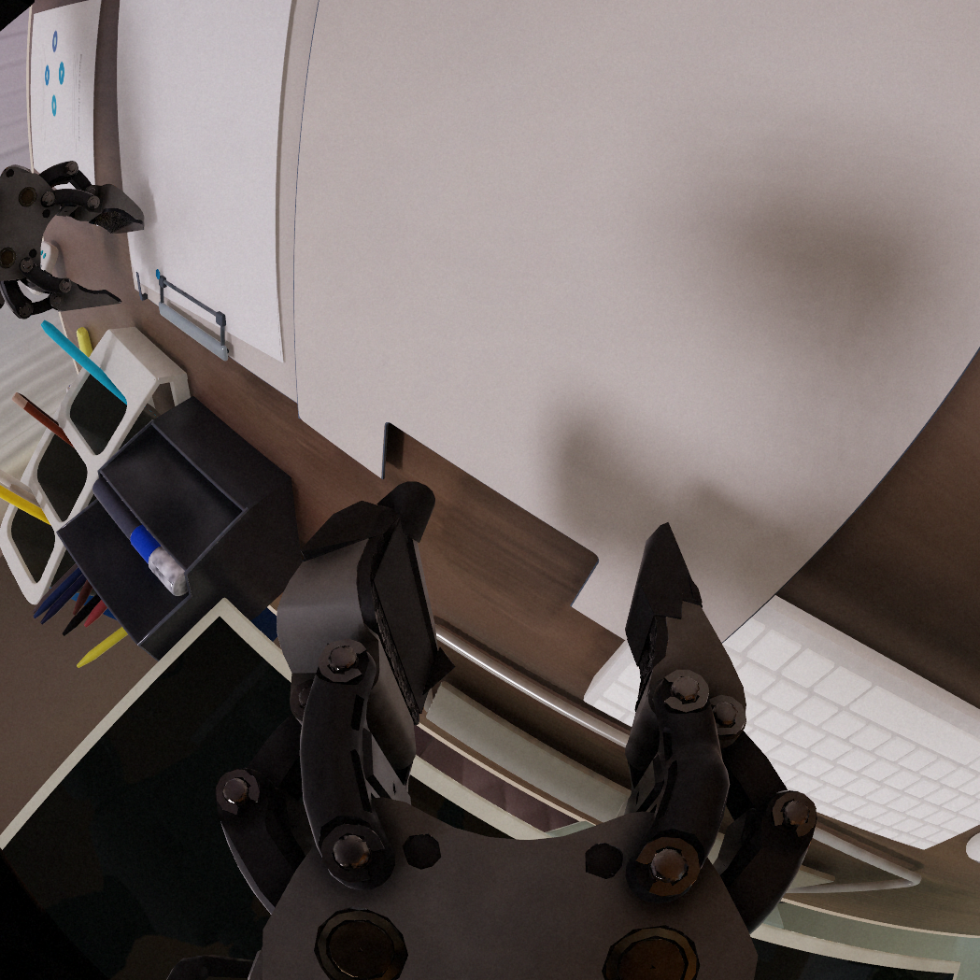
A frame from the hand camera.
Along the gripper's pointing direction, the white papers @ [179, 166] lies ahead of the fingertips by 168 mm.
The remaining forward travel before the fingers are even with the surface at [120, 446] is 141 mm.
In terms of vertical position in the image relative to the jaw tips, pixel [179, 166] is further up.
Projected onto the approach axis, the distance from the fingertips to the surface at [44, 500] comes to 99 mm.
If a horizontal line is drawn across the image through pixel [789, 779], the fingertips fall above it.
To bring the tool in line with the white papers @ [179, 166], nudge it left.
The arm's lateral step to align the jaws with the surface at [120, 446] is 320 mm left.
